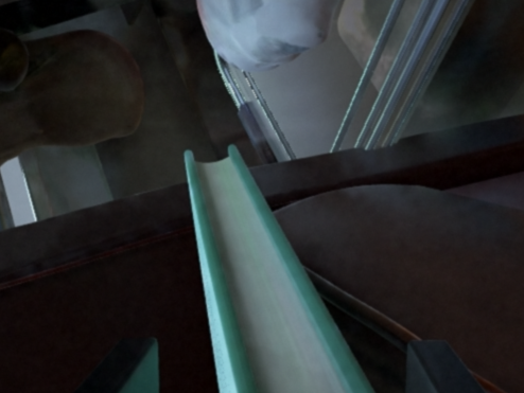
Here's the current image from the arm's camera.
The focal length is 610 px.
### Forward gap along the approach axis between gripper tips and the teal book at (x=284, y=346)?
2.5 centimetres

